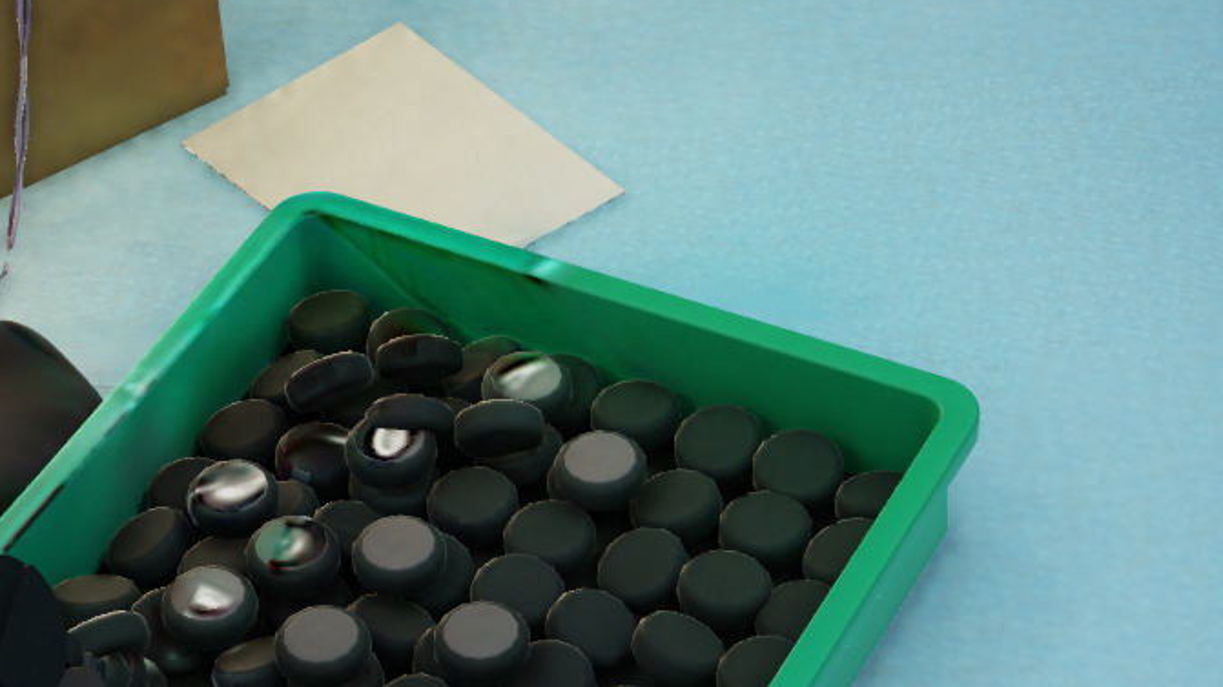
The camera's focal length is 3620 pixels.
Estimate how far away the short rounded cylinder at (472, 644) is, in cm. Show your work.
True size ≈ 4.3 cm
Edge pixels: (434, 644), (529, 644)
Apparent size = 529 - 434 = 95 px
Depth = focal length * true size / apparent size = 3620 * 4.3 / 95 = 163.9 cm
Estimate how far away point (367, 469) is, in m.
1.714
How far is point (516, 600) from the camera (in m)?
1.670
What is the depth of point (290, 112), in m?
1.994
